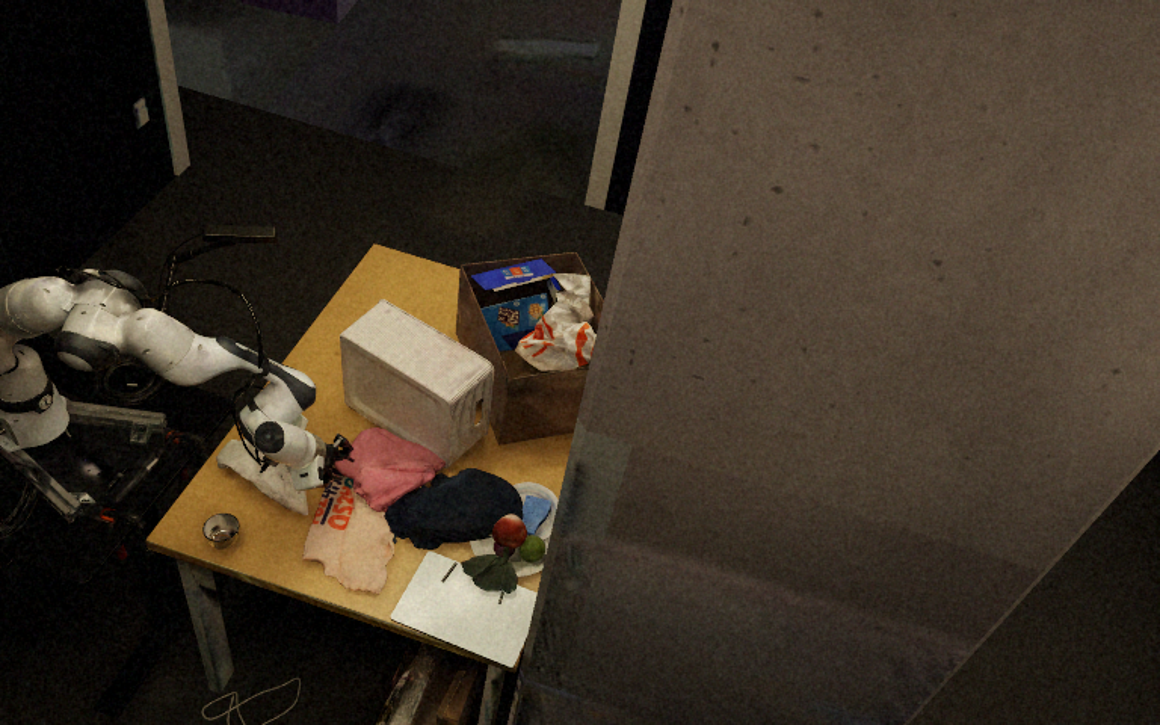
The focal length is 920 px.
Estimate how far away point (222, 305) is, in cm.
376.0
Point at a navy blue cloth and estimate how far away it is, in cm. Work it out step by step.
Pixel: (479, 497)
Opposite edges: (386, 521), (519, 494)
Size in the image = √((519 - 386)² + (521 - 494)²) = 136 px
Physical size ≈ 33.3 cm
Depth = focal length · physical size / size in the image = 920 · 33.3 / 136 = 225.3 cm
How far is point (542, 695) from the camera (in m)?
2.12
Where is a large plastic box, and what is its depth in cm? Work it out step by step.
Pixel: (381, 357)
Opposite edges: (340, 334), (489, 428)
Size in the image = √((489 - 340)² + (428 - 334)²) = 176 px
Physical size ≈ 46.2 cm
Depth = focal length · physical size / size in the image = 920 · 46.2 / 176 = 241.5 cm
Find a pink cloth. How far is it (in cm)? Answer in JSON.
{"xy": [378, 465], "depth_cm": 232.2}
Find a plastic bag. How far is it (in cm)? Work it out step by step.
Pixel: (561, 346)
Opposite edges: (544, 371), (590, 282)
Size in the image = √((590 - 544)² + (371 - 282)²) = 100 px
Physical size ≈ 28.4 cm
Depth = focal length · physical size / size in the image = 920 · 28.4 / 100 = 261.3 cm
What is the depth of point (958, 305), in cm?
116.8
